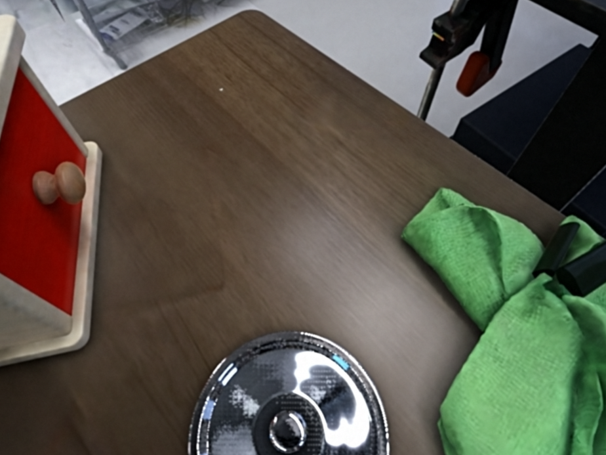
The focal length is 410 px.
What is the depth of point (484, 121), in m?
0.91
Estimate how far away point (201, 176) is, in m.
0.29
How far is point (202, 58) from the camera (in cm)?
35.9
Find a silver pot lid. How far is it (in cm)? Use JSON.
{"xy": [298, 425], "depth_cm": 19.1}
